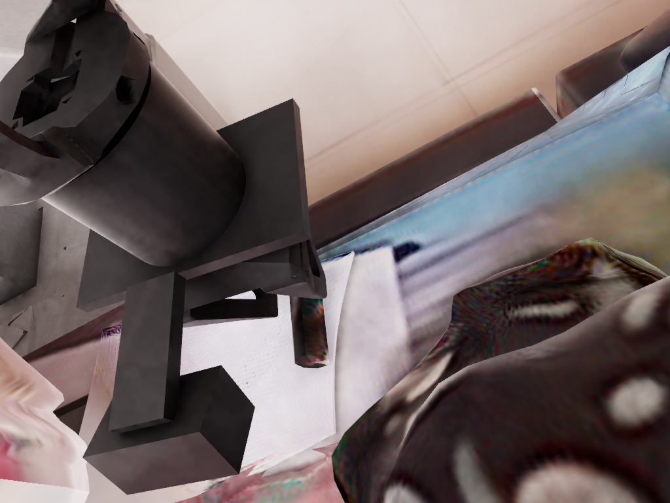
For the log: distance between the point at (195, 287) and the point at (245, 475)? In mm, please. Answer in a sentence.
The 3D distance between the point at (195, 287) and the point at (245, 475) comes to 115 mm.
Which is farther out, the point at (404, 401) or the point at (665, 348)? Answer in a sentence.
Depth comparison of the point at (404, 401) and the point at (665, 348): the farther is the point at (404, 401).
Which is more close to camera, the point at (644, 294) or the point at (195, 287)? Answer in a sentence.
Looking at the point at (644, 294) and the point at (195, 287), what sits nearer the lens is the point at (644, 294).
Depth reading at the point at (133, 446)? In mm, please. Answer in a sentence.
From where the picture was taken, the point at (133, 446) is about 149 mm away.
